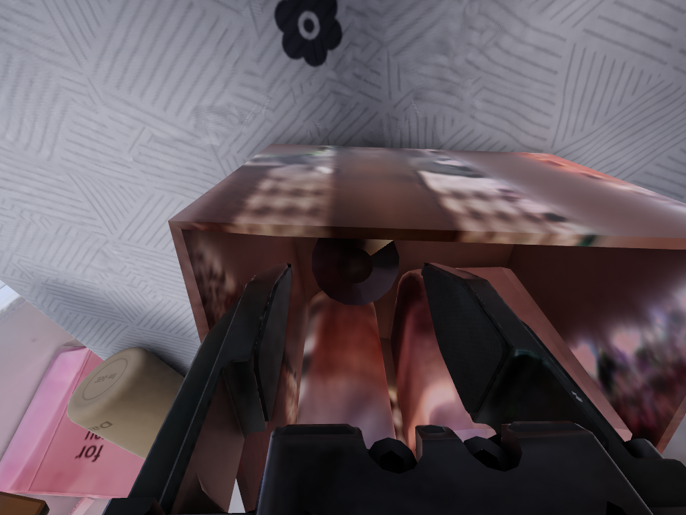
Prompt: How far back from the lens is pixel <397, 60>?
[A] 78 millimetres
[B] 142 millimetres
[C] 43 millimetres
[D] 259 millimetres
Response: [B] 142 millimetres

Prompt: How far back from the lens is pixel <459, 334>?
[A] 170 millimetres
[B] 79 millimetres
[C] 17 millimetres
[D] 37 millimetres
Response: [B] 79 millimetres

Prompt: How far back from the lens is pixel <170, 380>?
[A] 283 millimetres
[B] 567 millimetres
Response: [A] 283 millimetres

Prompt: How far back from the lens is pixel <221, 278>?
[A] 559 millimetres
[B] 314 millimetres
[C] 99 millimetres
[D] 176 millimetres
Response: [C] 99 millimetres

Prompt: How far back from the lens is pixel <626, 233>?
[A] 82 millimetres
[B] 54 millimetres
Response: [A] 82 millimetres

Prompt: How far back from the lens is pixel <99, 198>?
[A] 189 millimetres
[B] 1556 millimetres
[C] 771 millimetres
[D] 382 millimetres
Response: [A] 189 millimetres

Prompt: What's the range from the camera to pixel <114, 298>?
[A] 248 millimetres
[B] 142 millimetres
Response: [A] 248 millimetres

Prompt: Please determine how far apart pixel <170, 380> and pixel <221, 278> are.
[A] 257 millimetres
[B] 1167 millimetres
[C] 120 millimetres
[D] 547 millimetres
Response: [A] 257 millimetres

